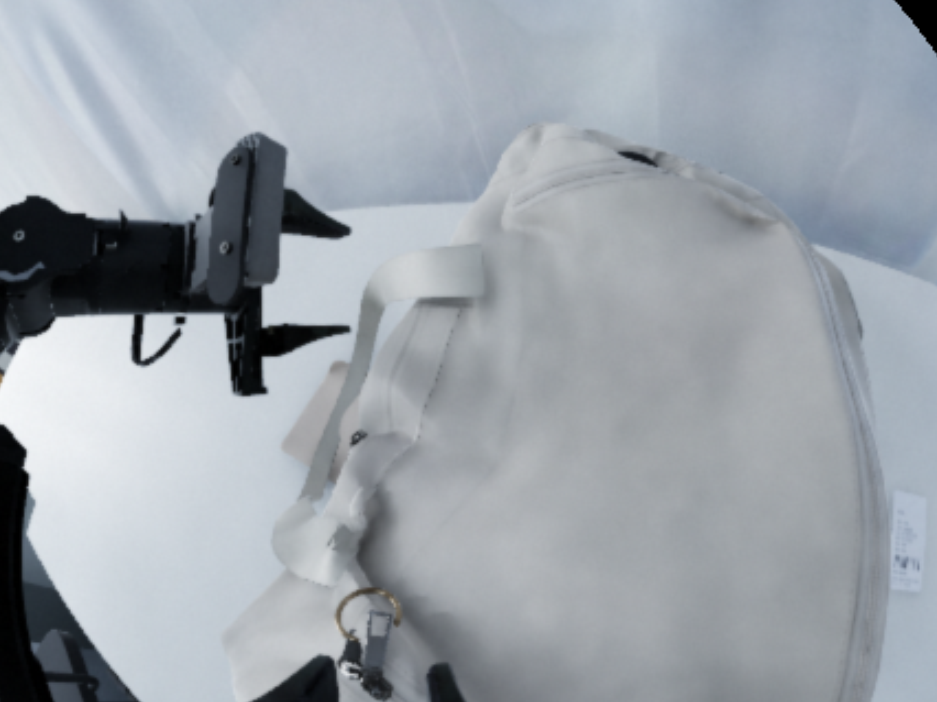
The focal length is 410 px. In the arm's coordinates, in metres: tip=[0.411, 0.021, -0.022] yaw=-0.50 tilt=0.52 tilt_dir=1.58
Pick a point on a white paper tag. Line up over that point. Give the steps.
White paper tag: at (896, 500)
Where the gripper would land: (440, 657)
Error right in the image ≈ 0.384 m
Error up in the image ≈ 0.036 m
Image right, in the arm's axes = (cos(yaw), sin(yaw)) = (cos(-0.50), sin(-0.50)) = (0.878, -0.479)
Image up, in the arm's axes = (-sin(yaw), cos(yaw)) = (0.479, 0.878)
Move = error right × image right + error up × image up = 0.384 × (0.878, -0.479) + 0.036 × (0.479, 0.878) = (0.354, -0.152) m
Target = tip + move = (0.411, 0.021) + (0.354, -0.152) = (0.765, -0.131) m
Length of the move = √(0.354² + (-0.152)²) = 0.385 m
Lined up before moving (within 0.02 m)? 0.385 ≥ 0.02, so no
